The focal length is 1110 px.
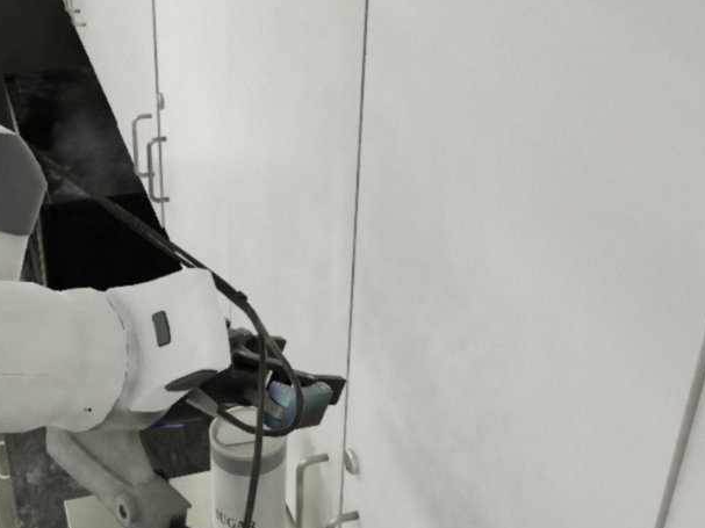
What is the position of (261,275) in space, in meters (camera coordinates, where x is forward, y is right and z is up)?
(1.195, -0.098, -0.013)

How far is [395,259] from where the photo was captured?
80.7cm

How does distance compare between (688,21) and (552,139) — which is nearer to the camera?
(688,21)

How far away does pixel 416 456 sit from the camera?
0.829 m

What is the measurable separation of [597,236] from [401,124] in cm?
24.4

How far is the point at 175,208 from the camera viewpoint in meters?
1.631

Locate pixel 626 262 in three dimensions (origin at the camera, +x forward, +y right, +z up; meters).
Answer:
(0.523, 0.128, 0.001)

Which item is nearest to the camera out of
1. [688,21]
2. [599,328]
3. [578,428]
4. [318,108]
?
[688,21]

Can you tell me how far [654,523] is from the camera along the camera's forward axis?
0.536m

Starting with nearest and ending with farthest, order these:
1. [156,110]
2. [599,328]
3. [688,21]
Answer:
[688,21], [599,328], [156,110]

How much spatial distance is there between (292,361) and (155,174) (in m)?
0.702

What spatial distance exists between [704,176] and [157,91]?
4.149 feet

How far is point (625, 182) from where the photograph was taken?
1.684ft

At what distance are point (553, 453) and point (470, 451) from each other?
0.116 metres

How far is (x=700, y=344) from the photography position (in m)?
0.479

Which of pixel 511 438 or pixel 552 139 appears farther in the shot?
pixel 511 438

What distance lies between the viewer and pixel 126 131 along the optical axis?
196.6 centimetres

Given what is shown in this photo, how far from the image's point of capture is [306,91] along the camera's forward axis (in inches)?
37.24

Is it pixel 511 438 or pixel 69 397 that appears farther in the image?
pixel 511 438

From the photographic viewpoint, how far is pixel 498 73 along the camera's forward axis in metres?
0.613

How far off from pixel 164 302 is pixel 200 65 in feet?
2.383

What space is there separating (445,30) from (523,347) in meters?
0.195

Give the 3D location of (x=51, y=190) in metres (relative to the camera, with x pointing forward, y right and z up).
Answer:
(2.064, -0.568, 0.138)
